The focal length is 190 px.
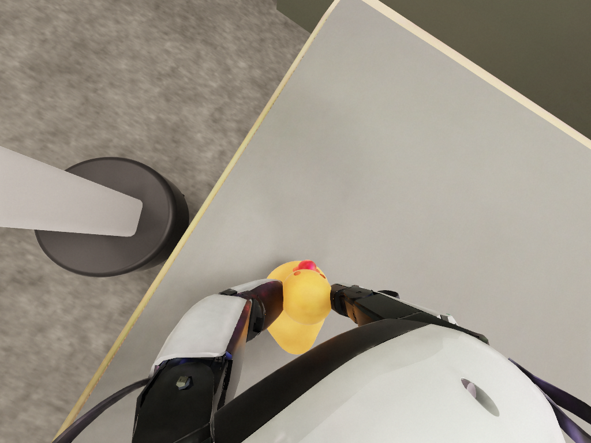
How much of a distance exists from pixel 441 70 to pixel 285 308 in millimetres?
421

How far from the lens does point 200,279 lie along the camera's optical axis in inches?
8.11

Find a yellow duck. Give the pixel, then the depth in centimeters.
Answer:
[309, 310], 12.7 centimeters

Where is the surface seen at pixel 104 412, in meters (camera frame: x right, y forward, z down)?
(-0.176, 0.177, 0.176)

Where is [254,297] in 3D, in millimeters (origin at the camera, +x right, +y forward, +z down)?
(-25, 116, 46)

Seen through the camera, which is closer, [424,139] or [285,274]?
[285,274]

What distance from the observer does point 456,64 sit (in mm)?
313

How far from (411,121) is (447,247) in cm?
18.7

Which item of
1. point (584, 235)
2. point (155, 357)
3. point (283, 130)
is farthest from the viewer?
point (584, 235)

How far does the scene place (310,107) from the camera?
0.840 ft

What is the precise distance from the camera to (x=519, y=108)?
0.324m

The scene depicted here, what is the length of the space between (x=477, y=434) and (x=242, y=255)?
0.675 feet

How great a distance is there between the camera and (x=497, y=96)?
319 mm

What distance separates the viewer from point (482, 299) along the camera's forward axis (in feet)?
0.862

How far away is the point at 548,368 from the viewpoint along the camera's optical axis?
0.267 m

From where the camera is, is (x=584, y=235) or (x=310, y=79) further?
(x=584, y=235)

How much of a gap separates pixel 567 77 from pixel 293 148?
141.8 cm

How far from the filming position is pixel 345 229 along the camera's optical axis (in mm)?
242
